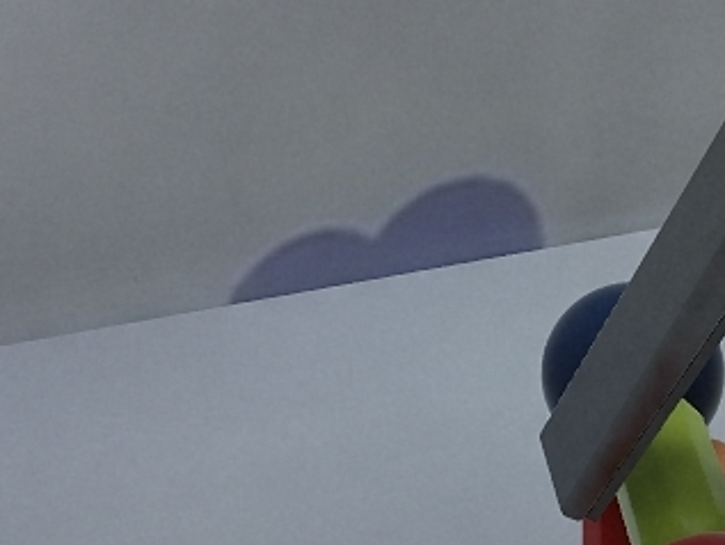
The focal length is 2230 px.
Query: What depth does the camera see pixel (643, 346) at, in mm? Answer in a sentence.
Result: The camera is 345 mm from pixel (643, 346).
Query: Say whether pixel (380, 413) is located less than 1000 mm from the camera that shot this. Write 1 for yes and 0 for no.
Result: 1
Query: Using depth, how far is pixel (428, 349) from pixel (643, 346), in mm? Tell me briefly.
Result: Approximately 277 mm.
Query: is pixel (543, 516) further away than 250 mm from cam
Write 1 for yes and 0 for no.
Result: 1
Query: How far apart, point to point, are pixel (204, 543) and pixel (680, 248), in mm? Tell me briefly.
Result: Roughly 224 mm in a straight line.
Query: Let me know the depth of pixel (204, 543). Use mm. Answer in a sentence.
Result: I'd estimate 541 mm.
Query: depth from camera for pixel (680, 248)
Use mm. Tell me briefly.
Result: 347 mm.
